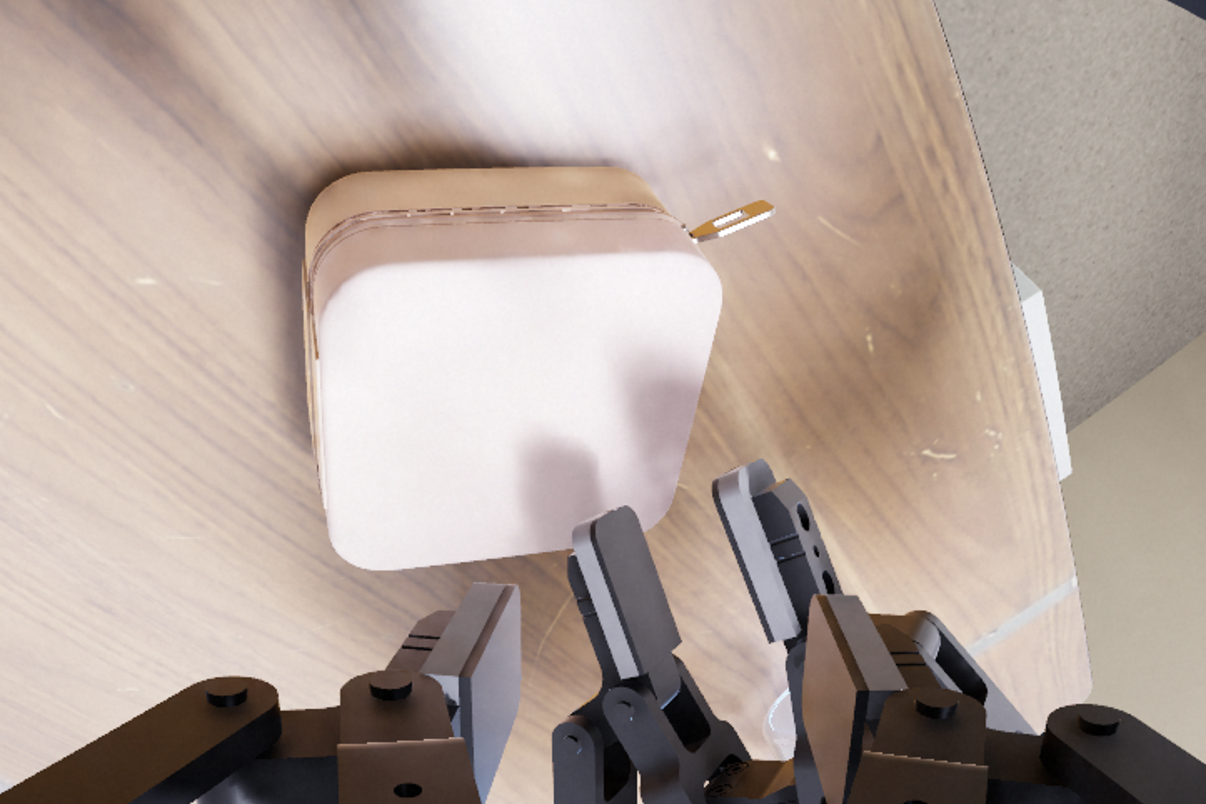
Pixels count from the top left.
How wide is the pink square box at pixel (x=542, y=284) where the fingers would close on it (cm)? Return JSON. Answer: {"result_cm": 9.9}
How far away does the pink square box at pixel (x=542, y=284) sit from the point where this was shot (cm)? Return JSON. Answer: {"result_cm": 22.1}
